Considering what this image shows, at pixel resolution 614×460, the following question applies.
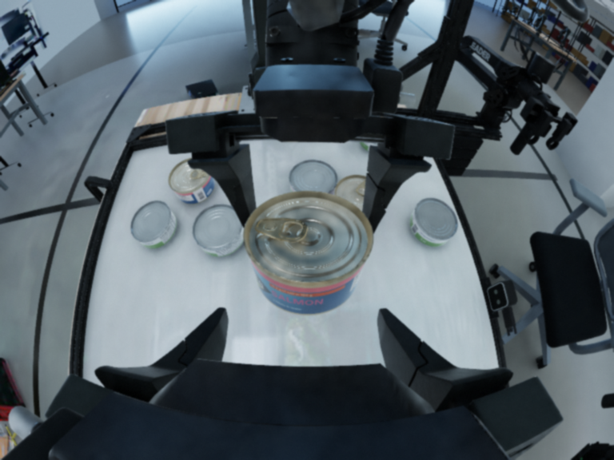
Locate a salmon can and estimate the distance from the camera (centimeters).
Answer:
(297, 263), 15.9 centimeters

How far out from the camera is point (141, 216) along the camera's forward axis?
422 mm

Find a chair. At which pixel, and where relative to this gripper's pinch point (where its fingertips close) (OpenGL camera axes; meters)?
(562, 301), offset (1.001, -0.231, -0.529)

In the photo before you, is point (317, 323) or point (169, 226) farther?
point (169, 226)

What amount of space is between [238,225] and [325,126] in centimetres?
34.1

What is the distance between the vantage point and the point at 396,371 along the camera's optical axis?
10.8 cm

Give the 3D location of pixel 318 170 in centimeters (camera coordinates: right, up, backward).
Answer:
(2.1, 10.8, -47.3)

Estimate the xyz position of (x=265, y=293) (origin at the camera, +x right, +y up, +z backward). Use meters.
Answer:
(-0.029, -0.044, -0.178)

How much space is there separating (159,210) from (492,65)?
861 millimetres

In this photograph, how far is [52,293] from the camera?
43.94 inches

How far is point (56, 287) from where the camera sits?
113.9 centimetres

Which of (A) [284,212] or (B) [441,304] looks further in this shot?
(B) [441,304]

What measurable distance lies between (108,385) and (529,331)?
174.3 cm

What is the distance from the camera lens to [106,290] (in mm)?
382

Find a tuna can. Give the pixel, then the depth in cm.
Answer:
(428, 226), 42.0 cm

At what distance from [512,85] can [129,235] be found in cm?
94.0

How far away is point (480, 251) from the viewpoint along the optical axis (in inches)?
51.25

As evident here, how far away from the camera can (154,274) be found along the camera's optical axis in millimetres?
402

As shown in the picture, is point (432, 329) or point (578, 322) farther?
point (578, 322)

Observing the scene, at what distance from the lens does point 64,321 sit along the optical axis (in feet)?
3.426
